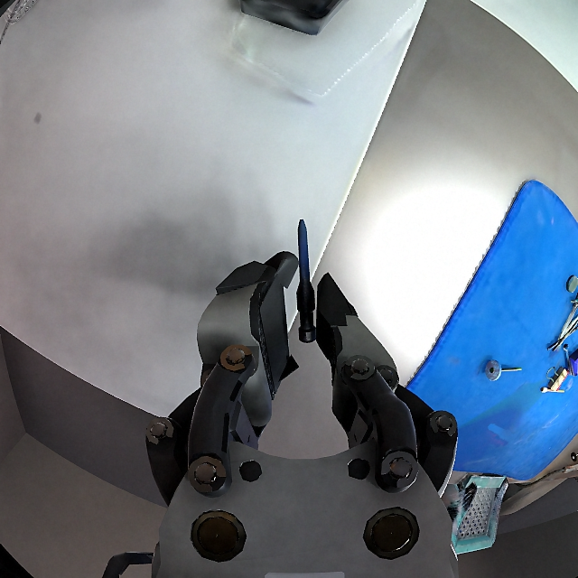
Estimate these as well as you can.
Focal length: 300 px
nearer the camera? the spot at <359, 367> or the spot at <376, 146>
The spot at <359, 367>
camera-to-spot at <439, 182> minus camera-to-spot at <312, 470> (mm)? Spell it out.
Eighty millimetres
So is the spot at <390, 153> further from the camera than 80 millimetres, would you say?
Yes
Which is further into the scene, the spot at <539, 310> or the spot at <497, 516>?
The spot at <497, 516>
